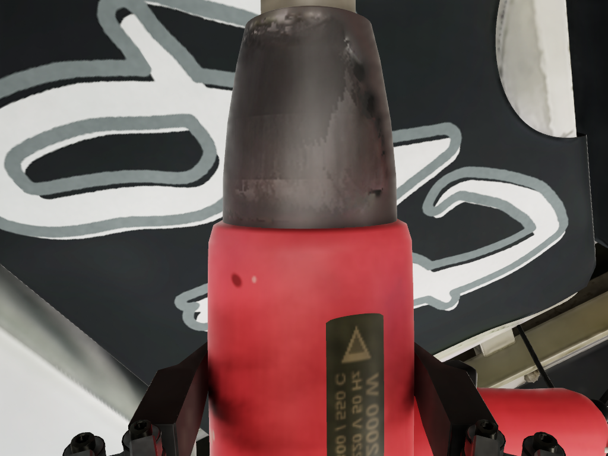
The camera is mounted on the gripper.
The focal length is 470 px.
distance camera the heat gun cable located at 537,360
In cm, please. roughly 44.1 centimetres
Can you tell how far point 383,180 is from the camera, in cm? roughly 14.5 centimetres
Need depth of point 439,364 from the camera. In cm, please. roughly 15.4 centimetres
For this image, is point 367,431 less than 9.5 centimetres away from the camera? no
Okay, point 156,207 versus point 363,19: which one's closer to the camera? point 363,19
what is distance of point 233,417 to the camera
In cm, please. roughly 14.4 centimetres
